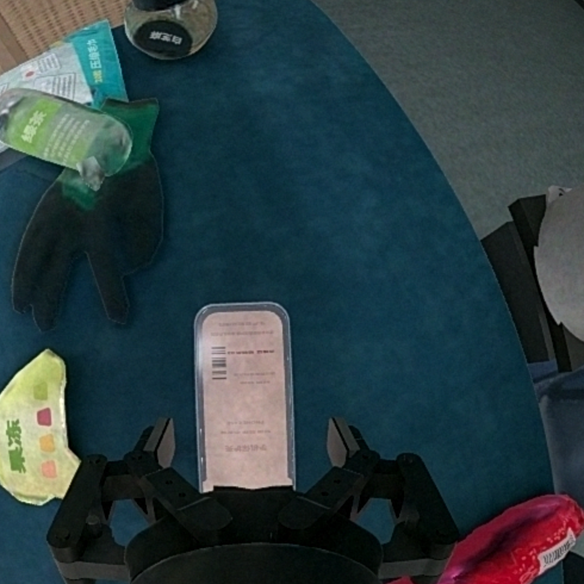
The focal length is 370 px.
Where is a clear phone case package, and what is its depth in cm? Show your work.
Location: (225, 412)
Endpoints: (195, 398), (292, 395)
Span in the image = sqrt((292 - 195)^2 + (398 - 395)^2) = 97 px
Actual span ≈ 6.8 cm
Depth = focal length * actual span / span in the image = 370 * 6.8 / 97 = 25.9 cm
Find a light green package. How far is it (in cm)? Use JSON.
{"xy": [29, 412], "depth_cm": 23.3}
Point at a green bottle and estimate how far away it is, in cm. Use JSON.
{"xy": [82, 129], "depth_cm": 23.1}
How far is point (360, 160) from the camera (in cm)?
29.7
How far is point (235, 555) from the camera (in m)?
0.065
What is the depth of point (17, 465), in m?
0.224
